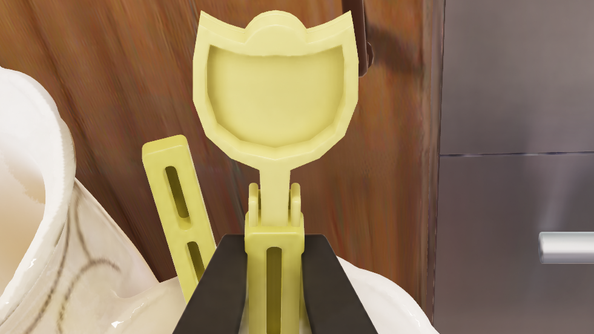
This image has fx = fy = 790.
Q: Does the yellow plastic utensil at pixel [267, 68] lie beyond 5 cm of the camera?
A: Yes
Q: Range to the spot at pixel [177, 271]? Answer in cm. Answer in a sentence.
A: The depth is 16.7 cm.
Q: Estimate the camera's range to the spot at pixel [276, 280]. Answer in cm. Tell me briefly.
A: 13.6 cm or so.
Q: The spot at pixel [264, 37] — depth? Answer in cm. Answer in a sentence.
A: It's roughly 10.3 cm from the lens.
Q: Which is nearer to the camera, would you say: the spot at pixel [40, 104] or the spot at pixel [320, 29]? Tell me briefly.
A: The spot at pixel [320, 29].
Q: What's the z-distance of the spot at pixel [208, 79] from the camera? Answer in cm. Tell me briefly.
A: Depth: 11.0 cm.
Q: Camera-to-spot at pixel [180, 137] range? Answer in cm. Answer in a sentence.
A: Its depth is about 16.0 cm.
